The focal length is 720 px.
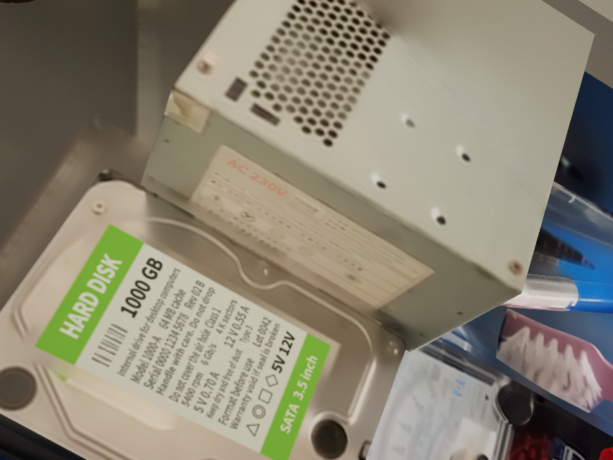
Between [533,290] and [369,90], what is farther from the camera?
[533,290]

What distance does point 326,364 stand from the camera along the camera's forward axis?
29.2 cm

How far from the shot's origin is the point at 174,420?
0.262 m

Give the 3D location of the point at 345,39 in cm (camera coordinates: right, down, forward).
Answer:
(1.5, -7.5, 28.6)

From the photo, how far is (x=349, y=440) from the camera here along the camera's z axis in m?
0.282

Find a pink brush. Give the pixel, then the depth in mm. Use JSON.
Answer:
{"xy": [540, 361], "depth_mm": 381}

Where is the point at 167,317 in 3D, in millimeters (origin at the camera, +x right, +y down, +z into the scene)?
(-54, 34, 277)

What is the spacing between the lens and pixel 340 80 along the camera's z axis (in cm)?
27.6

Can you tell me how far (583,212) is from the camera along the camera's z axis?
44.7cm

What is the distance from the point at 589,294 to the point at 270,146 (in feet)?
0.815

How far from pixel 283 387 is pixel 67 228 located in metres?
0.104

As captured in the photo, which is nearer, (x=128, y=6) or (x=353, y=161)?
(x=353, y=161)

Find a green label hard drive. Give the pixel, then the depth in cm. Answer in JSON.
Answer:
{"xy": [134, 364], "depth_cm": 26.5}

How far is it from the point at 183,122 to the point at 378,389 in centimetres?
13.2

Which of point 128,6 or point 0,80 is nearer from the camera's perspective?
point 0,80

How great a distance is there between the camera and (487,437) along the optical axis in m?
0.364

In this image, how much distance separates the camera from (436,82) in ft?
0.964

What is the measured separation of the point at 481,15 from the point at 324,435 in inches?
7.55

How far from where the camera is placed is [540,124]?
12.01 inches
